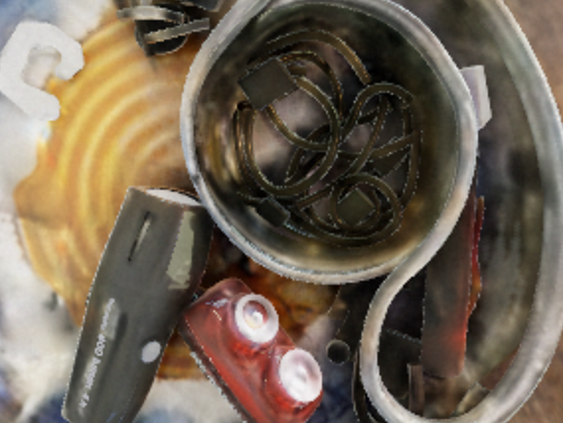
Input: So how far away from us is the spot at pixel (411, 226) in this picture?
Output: ~22.2 centimeters
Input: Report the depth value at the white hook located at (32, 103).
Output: ~23.7 centimeters
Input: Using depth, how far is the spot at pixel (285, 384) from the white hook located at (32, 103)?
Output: ~15.3 centimeters
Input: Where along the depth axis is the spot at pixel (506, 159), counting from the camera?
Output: ~22.2 centimeters
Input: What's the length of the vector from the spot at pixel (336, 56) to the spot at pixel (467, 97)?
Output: ~5.7 centimeters
